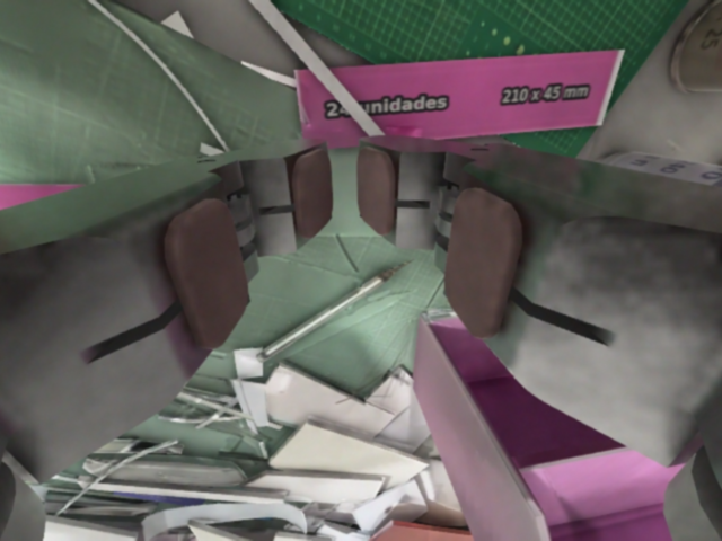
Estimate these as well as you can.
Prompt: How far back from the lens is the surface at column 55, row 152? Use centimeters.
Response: The distance from the camera to the surface at column 55, row 152 is 17.2 cm.

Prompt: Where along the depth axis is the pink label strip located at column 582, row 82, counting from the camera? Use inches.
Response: In this image, the depth of the pink label strip located at column 582, row 82 is roughly 8.4 in.

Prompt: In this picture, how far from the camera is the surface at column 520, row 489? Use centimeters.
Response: The range from the camera to the surface at column 520, row 489 is 16.2 cm.

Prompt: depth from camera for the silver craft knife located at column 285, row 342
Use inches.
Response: The depth of the silver craft knife located at column 285, row 342 is 10.3 in.

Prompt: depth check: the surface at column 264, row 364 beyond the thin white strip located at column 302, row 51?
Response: yes

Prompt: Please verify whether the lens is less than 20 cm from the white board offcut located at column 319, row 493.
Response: no

